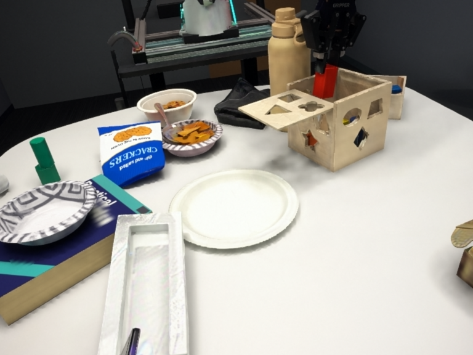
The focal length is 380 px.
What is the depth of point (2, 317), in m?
0.484
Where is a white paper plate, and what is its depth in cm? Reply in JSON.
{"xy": [225, 205], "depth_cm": 66.4}
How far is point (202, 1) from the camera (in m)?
1.100
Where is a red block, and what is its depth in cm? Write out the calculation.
Location: (329, 77)
Edge pixels: (314, 79), (335, 83)
Size in pixels = sqrt((335 - 314)^2 + (83 - 79)^2) = 21 px
Physical size ≈ 3.9 cm
Depth = focal length * physical size / size in pixels = 380 * 3.9 / 21 = 70.6 cm
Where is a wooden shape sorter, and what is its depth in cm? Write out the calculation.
Location: (373, 105)
Edge pixels: (306, 77), (348, 165)
Size in pixels = sqrt((348 - 306)^2 + (165 - 77)^2) = 98 px
Physical size ≈ 19.5 cm
Depth = focal length * physical size / size in pixels = 380 * 19.5 / 98 = 75.6 cm
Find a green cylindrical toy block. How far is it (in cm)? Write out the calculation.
Location: (39, 142)
Edge pixels: (36, 138), (48, 167)
Size in pixels = sqrt((48 - 36)^2 + (167 - 138)^2) = 31 px
Physical size ≈ 6.2 cm
Depth = focal length * physical size / size in pixels = 380 * 6.2 / 31 = 76.0 cm
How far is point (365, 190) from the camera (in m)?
0.665
